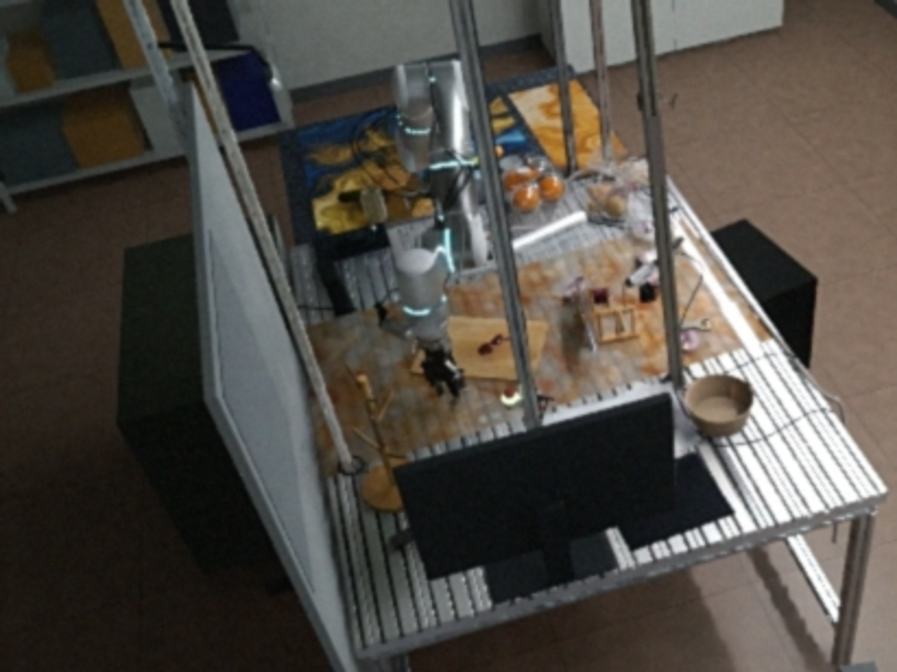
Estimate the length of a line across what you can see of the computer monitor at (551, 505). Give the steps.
Real size ≈ 53.9 cm
Edges: (415, 543), (676, 472)
Apparent size = √((676 − 415)² + (543 − 472)²) = 270 px
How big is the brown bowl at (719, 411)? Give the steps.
Real size ≈ 15.6 cm
Edges: (688, 405), (752, 405)
Apparent size = 752 − 688 = 64 px
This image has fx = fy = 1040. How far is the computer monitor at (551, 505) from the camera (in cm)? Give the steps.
Distance from the camera = focal length × real size / apparent size = 1040 × 53.9 / 270 = 207.6 cm
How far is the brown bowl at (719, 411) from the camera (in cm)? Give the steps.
Distance from the camera = focal length × real size / apparent size = 1040 × 15.6 / 64 = 253.5 cm
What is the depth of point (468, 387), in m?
2.686
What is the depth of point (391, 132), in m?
3.882
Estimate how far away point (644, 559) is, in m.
2.238
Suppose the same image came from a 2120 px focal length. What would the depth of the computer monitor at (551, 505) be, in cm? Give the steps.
Distance from the camera = focal length × real size / apparent size = 2120 × 53.9 / 270 = 423.2 cm
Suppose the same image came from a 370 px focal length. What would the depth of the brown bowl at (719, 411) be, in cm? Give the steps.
Distance from the camera = focal length × real size / apparent size = 370 × 15.6 / 64 = 90.2 cm
